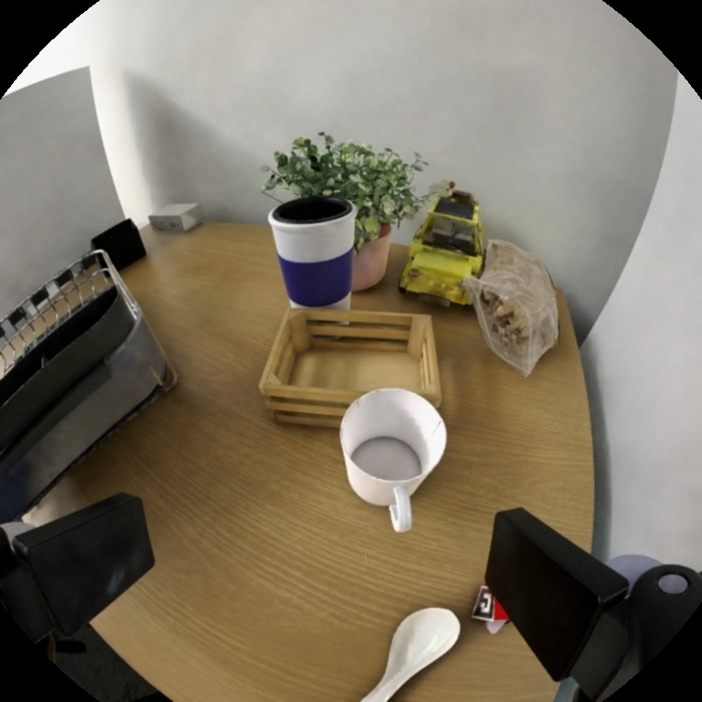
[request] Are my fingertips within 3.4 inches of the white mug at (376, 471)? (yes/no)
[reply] no
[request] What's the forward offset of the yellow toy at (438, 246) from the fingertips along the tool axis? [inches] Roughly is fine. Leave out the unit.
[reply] 12
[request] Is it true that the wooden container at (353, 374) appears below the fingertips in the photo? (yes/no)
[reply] no
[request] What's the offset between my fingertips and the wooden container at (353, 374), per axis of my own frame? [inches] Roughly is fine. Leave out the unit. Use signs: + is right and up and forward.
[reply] (+0, +2, +10)
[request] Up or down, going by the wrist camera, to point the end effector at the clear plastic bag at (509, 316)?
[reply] up
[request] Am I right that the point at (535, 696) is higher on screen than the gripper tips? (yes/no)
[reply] no
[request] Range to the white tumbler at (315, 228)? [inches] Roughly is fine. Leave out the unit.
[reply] 10
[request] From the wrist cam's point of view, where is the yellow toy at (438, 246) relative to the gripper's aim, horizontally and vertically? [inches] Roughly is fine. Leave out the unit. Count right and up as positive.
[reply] (+5, +9)
